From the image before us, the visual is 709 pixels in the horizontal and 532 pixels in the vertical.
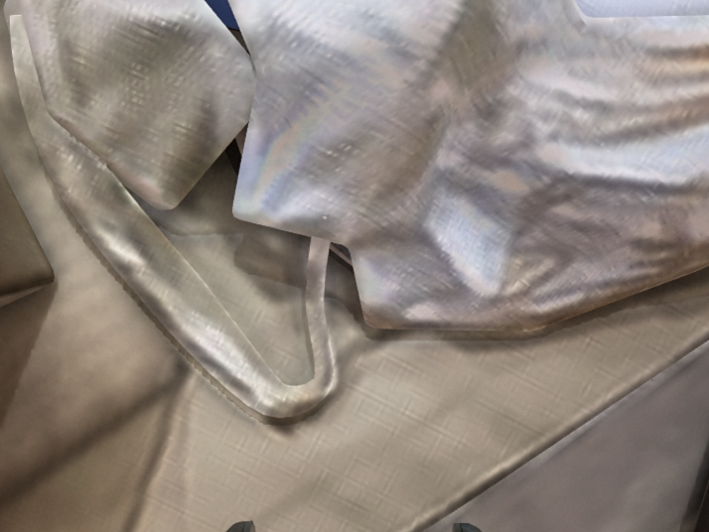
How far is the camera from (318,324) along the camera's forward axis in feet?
0.482

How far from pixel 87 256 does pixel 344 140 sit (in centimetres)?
8.2

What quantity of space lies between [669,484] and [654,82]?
12.0 centimetres

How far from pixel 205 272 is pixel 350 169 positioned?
0.055m

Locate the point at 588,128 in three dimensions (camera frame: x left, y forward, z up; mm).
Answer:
(-50, 116, 30)

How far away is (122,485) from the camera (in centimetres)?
15.6

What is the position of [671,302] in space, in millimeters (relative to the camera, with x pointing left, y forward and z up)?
(-90, 154, -10)

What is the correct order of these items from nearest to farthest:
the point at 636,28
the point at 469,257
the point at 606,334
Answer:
1. the point at 636,28
2. the point at 469,257
3. the point at 606,334

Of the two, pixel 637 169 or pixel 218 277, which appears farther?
pixel 218 277

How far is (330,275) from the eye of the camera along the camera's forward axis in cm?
15.2

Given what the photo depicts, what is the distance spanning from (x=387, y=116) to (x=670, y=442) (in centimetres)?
13.1

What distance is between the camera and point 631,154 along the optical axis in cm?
11.8

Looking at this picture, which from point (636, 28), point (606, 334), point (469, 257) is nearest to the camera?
point (636, 28)

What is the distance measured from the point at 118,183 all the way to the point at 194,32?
1.83 inches

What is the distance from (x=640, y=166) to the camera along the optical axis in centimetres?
11.8

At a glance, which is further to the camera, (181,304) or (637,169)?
(181,304)

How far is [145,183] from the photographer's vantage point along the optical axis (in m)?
0.140

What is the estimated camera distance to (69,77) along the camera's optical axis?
132mm

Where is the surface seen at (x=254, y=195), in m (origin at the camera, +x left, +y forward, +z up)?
(0.024, 0.131, 0.017)

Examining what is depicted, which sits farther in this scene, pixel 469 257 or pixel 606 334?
pixel 606 334

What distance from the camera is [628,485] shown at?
0.534 feet

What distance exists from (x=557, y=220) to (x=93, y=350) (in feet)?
0.424

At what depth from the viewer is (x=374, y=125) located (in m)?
0.116
